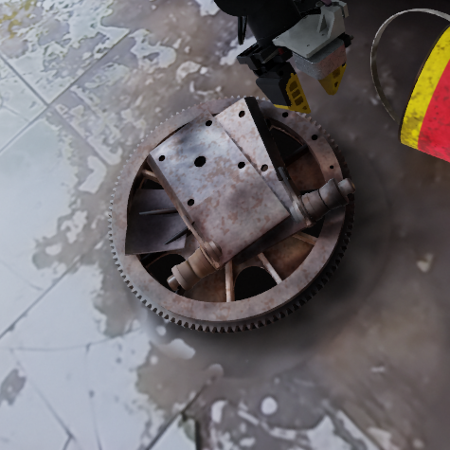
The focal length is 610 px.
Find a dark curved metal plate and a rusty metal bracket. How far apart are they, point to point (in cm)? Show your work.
Dark curved metal plate: pixel (150, 230), depth: about 79.2 cm
Rusty metal bracket: pixel (238, 194), depth: about 73.5 cm
Offset across the image: about 12.1 cm
Depth offset = 79.2 - 73.5 = 5.7 cm
Total distance = sqrt(offset across the image^2 + depth offset^2) = sqrt(12.1^2 + 5.7^2) = 13.4 cm
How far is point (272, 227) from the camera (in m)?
0.714
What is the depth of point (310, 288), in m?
0.705
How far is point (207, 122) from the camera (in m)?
0.812
